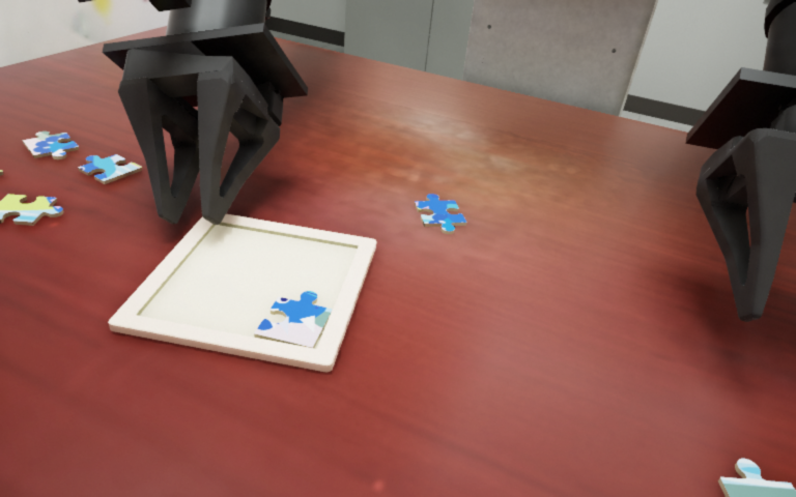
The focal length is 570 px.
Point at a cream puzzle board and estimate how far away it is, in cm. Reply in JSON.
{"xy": [228, 282], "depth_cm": 30.1}
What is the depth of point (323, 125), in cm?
49.5
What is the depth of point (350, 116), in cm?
51.9
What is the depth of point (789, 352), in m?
0.30
